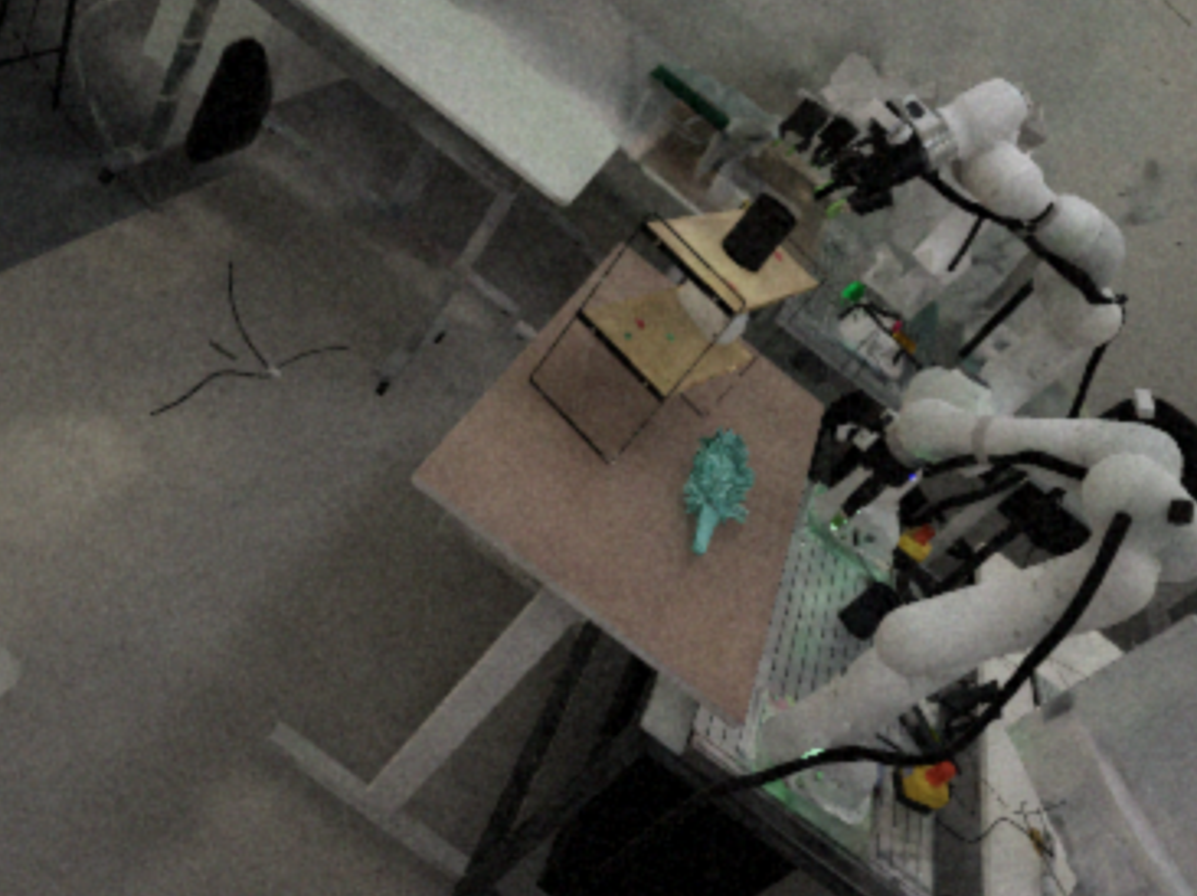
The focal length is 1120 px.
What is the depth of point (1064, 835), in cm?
182.8
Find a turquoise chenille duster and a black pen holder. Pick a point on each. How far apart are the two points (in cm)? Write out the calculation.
Turquoise chenille duster: at (708, 492), depth: about 190.3 cm
Black pen holder: at (750, 233), depth: about 178.7 cm
Difference in the image plane: about 40.7 cm
Depth difference = 190.3 - 178.7 = 11.6 cm
Total distance = sqrt(difference in the image plane^2 + depth difference^2) = sqrt(40.7^2 + 11.6^2) = 42.3 cm
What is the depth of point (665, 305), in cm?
202.0
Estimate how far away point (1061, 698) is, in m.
1.898
